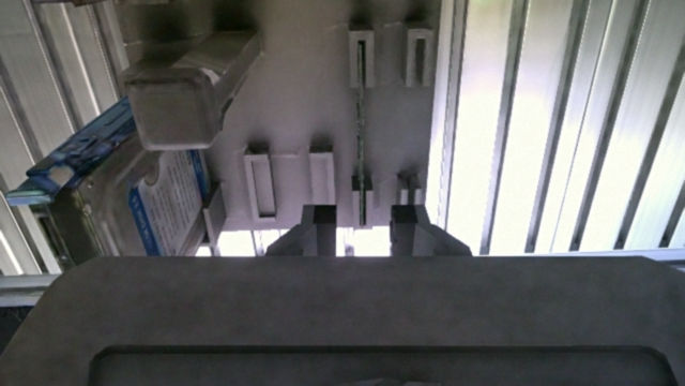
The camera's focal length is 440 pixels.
Tell me the distance from the viewpoint to the green memory stick at (360, 67). Roughly 0.27 meters from the viewpoint.
In terms of distance from the camera, by what margin does the point at (524, 39) exceed the point at (623, 280)? Around 0.17 meters deeper.
Using depth, how far is the green memory stick at (360, 67) from the point at (451, 136)? Roughly 0.11 meters.
What's the camera depth reading for the point at (451, 136)? 0.35 meters.
What distance separates the point at (167, 172) from the camera? The point at (167, 172) sits about 0.26 meters away.
depth check: the point at (386, 108) vs the point at (545, 202), which is farther The point at (545, 202) is further.
Between the point at (361, 116) and the point at (623, 280), how far is it? Roughly 0.19 meters.
What distance is the point at (361, 116) from the camera at? Around 0.29 meters.
